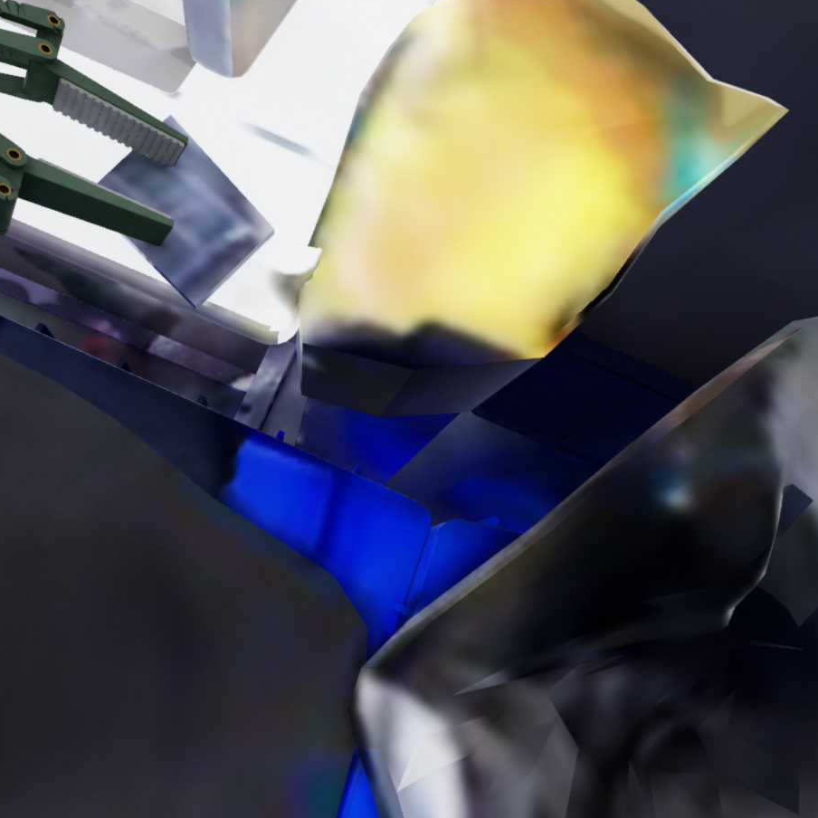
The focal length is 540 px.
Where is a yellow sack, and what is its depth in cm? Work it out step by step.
Pixel: (509, 101)
Endpoints: (367, 81), (599, 305)
Apparent size = √((599 − 367)² + (305 − 81)²) = 322 px
Actual size ≈ 22.8 cm
Distance = focal length × actual size ÷ apparent size = 540 × 22.8 ÷ 322 = 38.2 cm
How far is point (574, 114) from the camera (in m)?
0.387
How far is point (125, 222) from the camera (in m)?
0.298
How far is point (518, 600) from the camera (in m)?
0.440
